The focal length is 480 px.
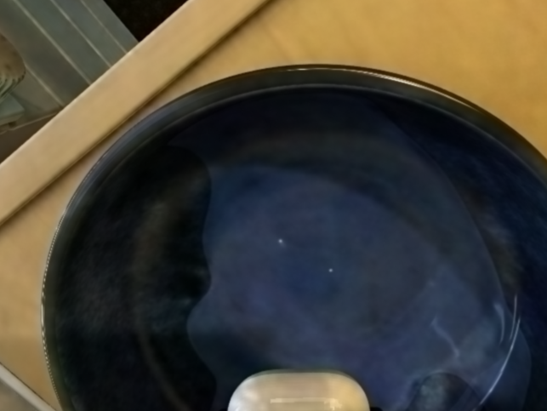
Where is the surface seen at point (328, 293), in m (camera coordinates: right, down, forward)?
(0.025, 0.038, 0.212)

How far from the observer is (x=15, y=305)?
0.243m

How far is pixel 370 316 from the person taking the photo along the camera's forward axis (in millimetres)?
216

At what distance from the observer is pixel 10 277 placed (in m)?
0.237

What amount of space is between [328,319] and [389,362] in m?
0.036

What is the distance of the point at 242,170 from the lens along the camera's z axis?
0.625ft

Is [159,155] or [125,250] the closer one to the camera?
[159,155]

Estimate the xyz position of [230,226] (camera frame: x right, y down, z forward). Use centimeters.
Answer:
(-1.7, 0.8, 20.5)

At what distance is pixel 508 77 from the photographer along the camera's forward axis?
0.599 ft

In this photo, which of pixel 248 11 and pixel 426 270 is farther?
pixel 426 270

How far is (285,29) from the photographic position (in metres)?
0.184

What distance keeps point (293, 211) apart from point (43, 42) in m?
0.403

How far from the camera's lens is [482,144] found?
14.6 cm

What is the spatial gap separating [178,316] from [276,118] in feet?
0.326

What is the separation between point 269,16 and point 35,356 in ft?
0.654

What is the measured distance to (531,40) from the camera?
0.176 meters

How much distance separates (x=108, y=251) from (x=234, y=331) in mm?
72

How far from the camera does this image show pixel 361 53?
18.5 centimetres

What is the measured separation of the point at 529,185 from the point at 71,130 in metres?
0.174

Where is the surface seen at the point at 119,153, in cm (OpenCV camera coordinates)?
(-4.2, -1.5, 13.8)

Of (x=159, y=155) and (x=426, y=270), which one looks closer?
(x=159, y=155)
